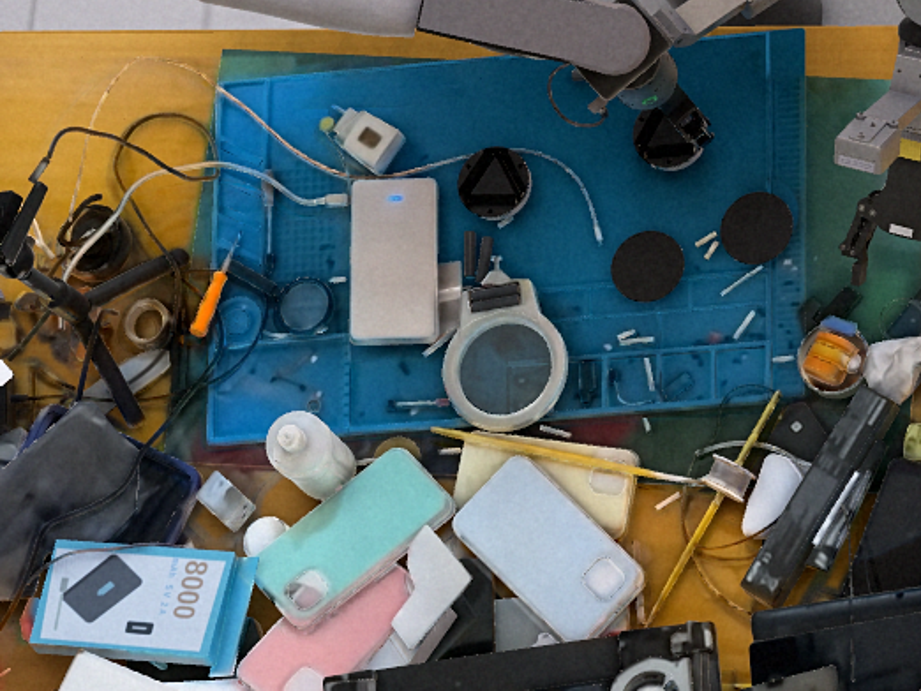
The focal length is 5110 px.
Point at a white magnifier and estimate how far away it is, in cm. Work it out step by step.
Position in the image: (512, 348)
Edge pixels: (489, 431), (528, 278)
Size in pixels = sqrt((528 - 489)^2 + (431 - 278)^2) = 158 px
True size ≈ 14.0 cm
Distance from the camera = focal length * true size / size in pixels = 5110 * 14.0 / 158 = 452.8 cm
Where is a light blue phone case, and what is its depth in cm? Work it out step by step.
Position in the image: (537, 552)
Edge pixels: (481, 487), (616, 616)
Size in pixels = sqrt((616 - 481)^2 + (616 - 487)^2) = 187 px
True size ≈ 17.0 cm
Distance from the camera = focal length * true size / size in pixels = 5110 * 17.0 / 187 = 464.5 cm
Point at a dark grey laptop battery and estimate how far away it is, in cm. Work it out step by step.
Position in the image: (808, 540)
Edge pixels: (799, 485), (853, 518)
Size in pixels = sqrt((853 - 799)^2 + (518 - 485)^2) = 63 px
True size ≈ 5.4 cm
Distance from the camera = focal length * true size / size in pixels = 5110 * 5.4 / 63 = 438.0 cm
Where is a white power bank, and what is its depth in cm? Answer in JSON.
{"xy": [408, 256], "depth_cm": 451.9}
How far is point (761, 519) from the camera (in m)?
4.363
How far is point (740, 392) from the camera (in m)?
4.421
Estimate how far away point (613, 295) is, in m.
4.482
